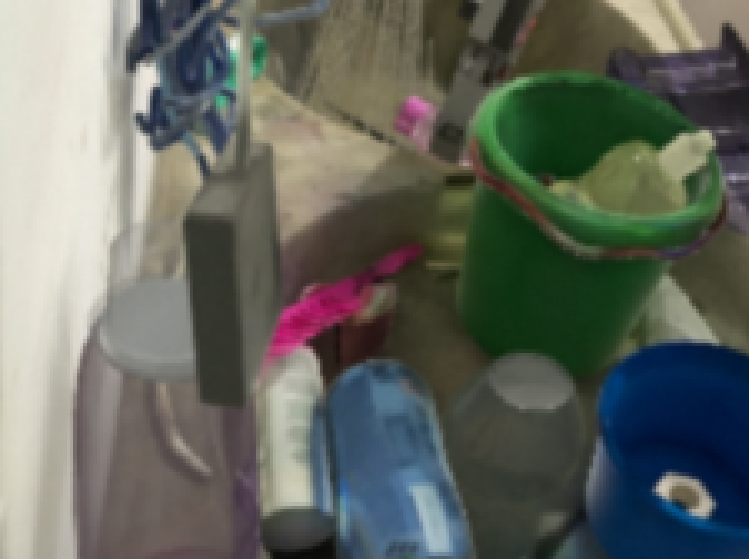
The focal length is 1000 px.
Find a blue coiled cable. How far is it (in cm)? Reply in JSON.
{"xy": [184, 68], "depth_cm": 54.3}
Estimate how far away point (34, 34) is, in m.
0.290
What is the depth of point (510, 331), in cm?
80.9
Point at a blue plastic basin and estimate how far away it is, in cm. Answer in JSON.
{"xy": [734, 430], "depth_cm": 74.6}
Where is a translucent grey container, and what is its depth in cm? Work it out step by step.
Pixel: (484, 437)
Edge pixels: (498, 359), (527, 505)
Apparent size = sqrt((527 - 498)**2 + (505 - 359)**2) = 149 px
Physical size ~ 10.8 cm
Depth = focal length * physical size / apparent size = 1000 * 10.8 / 149 = 72.5 cm
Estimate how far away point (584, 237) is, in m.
0.702
